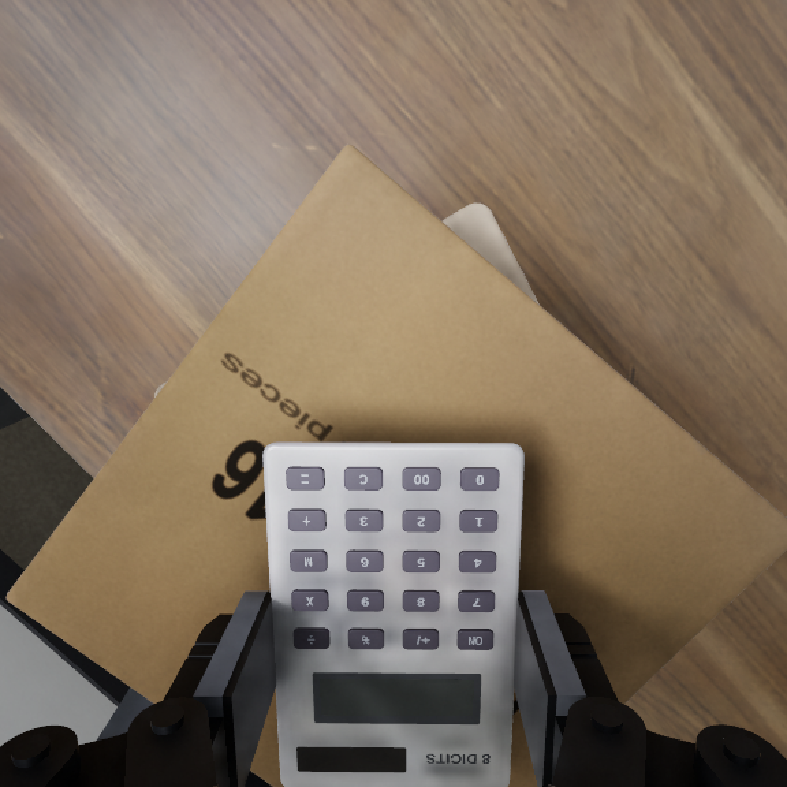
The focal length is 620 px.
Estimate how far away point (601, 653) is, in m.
0.17
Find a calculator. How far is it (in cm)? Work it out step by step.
Location: (376, 539)
Opposite edges: (273, 614), (516, 614)
Span in pixels = 516 - 273 = 243 px
Real span: about 5.3 cm
Distance from the camera = focal length * real span / span in pixels = 620 * 5.3 / 243 = 13.5 cm
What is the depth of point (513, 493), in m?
0.13
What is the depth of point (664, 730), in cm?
41.0
